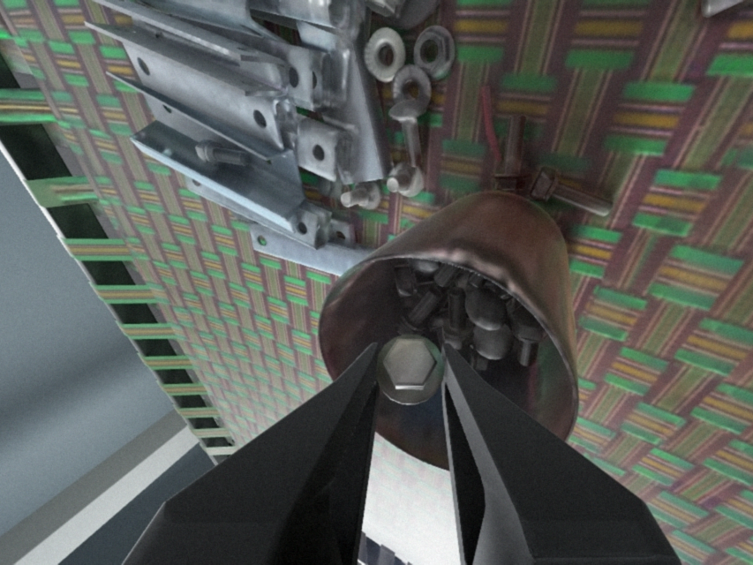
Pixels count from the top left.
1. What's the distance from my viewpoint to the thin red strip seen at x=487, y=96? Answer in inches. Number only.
6.9
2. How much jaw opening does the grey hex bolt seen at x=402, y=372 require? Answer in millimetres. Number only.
24
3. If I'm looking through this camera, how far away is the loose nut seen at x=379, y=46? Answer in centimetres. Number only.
17.7
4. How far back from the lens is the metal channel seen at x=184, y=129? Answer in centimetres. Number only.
25.4
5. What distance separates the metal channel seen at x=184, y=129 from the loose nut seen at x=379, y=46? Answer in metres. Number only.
0.198
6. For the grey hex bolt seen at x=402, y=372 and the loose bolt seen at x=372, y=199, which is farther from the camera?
loose bolt
